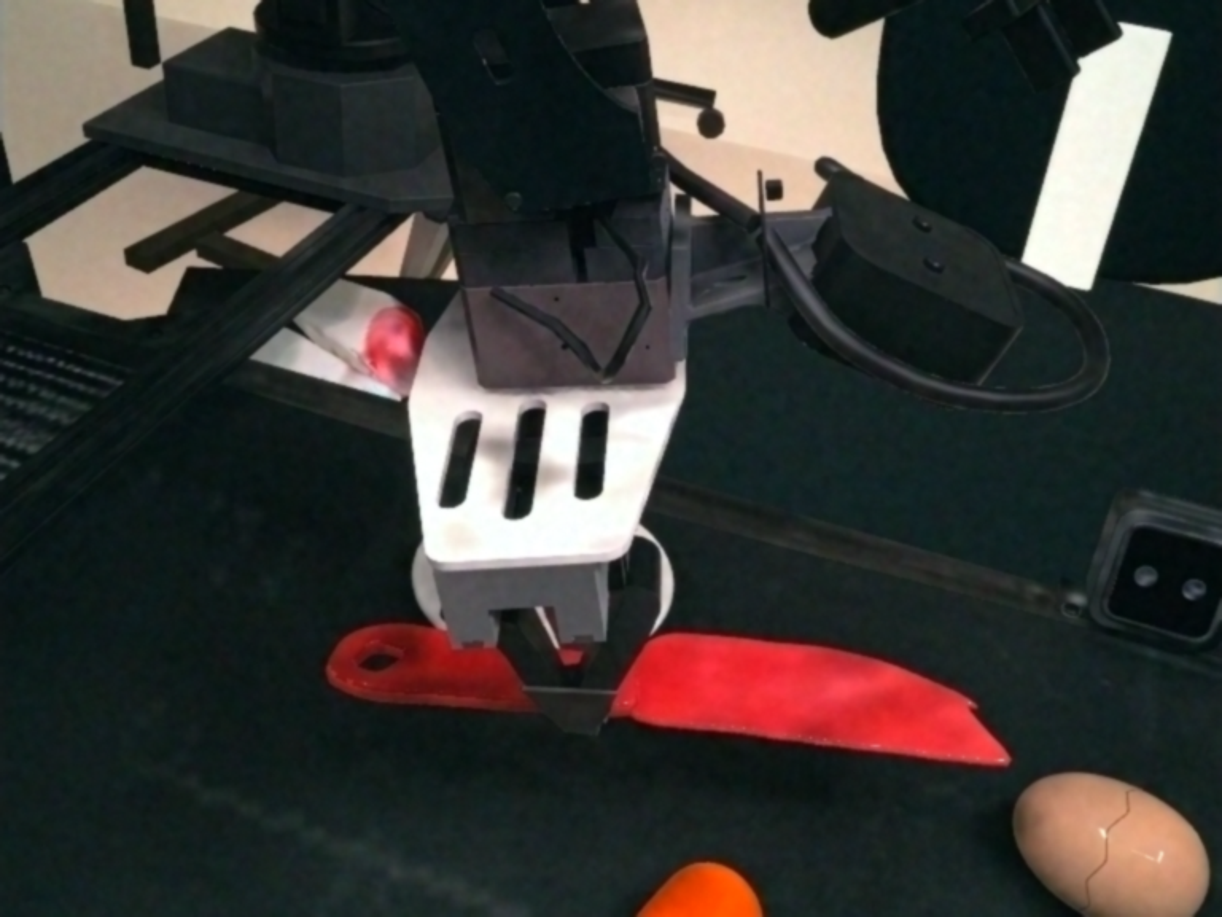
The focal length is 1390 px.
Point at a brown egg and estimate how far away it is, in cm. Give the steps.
Position in the image: (1132, 842)
Edge pixels: (1017, 844), (1202, 844)
Span in pixels = 1202 − 1017 = 185 px
Physical span ≈ 5.4 cm
Depth = focal length × physical span / span in pixels = 1390 × 5.4 / 185 = 40.6 cm
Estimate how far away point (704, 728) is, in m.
0.401
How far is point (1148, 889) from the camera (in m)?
0.409
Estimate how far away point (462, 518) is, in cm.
29.6
